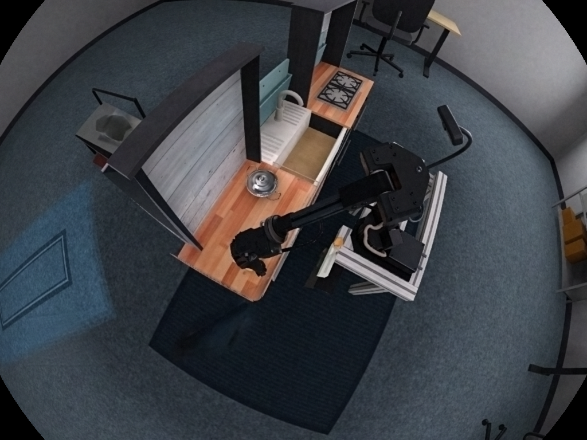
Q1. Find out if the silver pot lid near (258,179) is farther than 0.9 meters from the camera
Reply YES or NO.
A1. NO

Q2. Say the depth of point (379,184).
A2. about 0.266 meters

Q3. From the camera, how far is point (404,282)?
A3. about 0.570 meters

